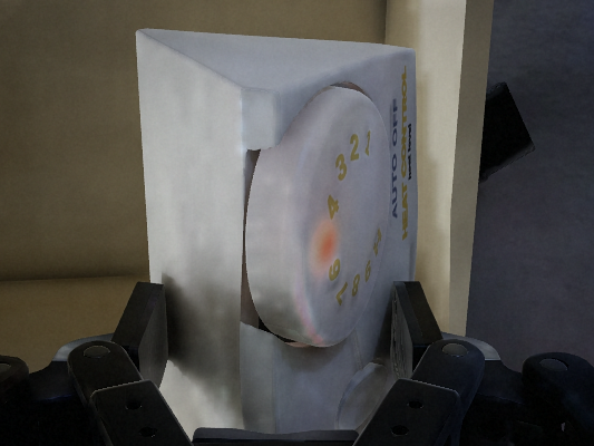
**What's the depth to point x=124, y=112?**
15.1 inches

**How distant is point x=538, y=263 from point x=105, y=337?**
36.0 inches

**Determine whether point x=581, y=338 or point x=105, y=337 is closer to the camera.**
Point x=105, y=337

